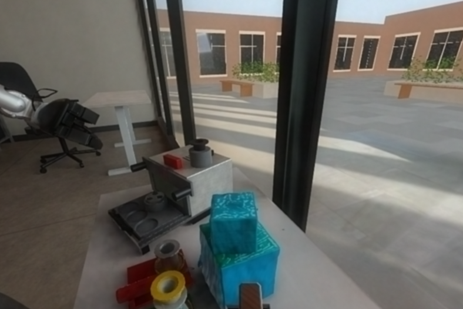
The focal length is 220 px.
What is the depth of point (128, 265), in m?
0.38
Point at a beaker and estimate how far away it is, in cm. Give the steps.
Location: (171, 258)
Endpoints: (154, 253), (177, 255)
Apparent span = sqrt((177 - 154)**2 + (255 - 253)**2) = 23 px
Real span ~ 3.6 cm
Depth = focal length * real span / apparent span = 220 * 3.6 / 23 = 34.4 cm
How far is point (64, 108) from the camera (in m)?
0.47
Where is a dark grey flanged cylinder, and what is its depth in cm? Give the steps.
Location: (197, 159)
Endpoints: (198, 138), (201, 168)
Apparent span = sqrt((201 - 198)**2 + (168 - 138)**2) = 30 px
Real span ~ 6.3 cm
Depth = focal length * real span / apparent span = 220 * 6.3 / 30 = 46.2 cm
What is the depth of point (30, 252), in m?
1.38
